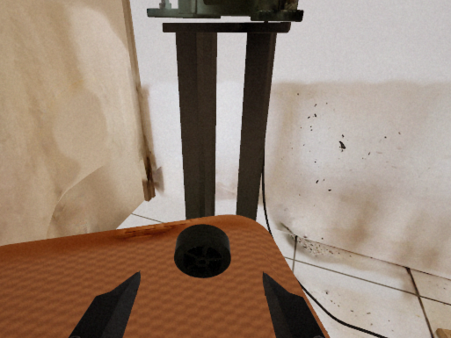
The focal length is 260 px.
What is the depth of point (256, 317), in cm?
16.7
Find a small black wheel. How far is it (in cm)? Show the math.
Pixel: (204, 262)
Edges: (174, 251), (230, 251)
Span in pixels = 230 - 174 = 56 px
Real span: about 3.9 cm
Depth = focal length * real span / span in pixels = 260 * 3.9 / 56 = 18.1 cm
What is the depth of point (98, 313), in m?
0.11
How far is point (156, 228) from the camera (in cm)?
24.1
